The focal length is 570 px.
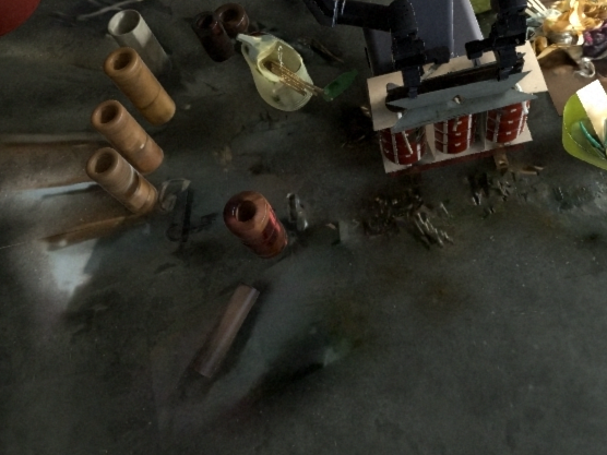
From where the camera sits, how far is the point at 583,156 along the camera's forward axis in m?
2.21

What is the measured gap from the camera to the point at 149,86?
8.493 ft

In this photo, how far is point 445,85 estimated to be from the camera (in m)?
1.96

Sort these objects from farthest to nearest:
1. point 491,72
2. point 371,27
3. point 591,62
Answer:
point 591,62 → point 491,72 → point 371,27

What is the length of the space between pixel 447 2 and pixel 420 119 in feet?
1.42

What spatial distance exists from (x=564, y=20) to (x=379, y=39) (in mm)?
843

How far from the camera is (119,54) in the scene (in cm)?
251.4

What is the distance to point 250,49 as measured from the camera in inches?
97.57

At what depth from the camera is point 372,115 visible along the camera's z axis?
6.717 ft

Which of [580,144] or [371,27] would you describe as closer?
[371,27]

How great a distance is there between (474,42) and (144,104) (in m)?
1.57

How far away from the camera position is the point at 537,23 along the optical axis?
2.54 m

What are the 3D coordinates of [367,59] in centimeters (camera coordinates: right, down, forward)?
(29.1, -76.8, 257.1)

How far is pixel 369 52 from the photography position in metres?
2.42

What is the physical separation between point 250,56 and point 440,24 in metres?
0.85

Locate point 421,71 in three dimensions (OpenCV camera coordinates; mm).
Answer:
(478, -631, 2269)

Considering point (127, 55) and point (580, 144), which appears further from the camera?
point (127, 55)
